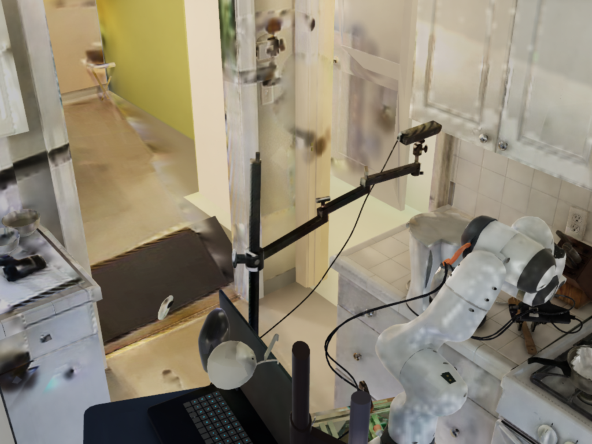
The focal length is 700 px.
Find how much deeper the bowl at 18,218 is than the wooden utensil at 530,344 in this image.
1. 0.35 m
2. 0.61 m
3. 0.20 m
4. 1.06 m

2

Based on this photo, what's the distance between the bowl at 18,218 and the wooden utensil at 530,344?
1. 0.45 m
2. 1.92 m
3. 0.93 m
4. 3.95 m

2

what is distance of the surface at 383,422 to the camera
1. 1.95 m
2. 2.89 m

1

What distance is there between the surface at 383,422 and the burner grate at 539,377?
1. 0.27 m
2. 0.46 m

2

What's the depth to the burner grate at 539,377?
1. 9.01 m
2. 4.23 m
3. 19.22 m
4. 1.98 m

4

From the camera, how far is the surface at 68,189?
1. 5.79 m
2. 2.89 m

2

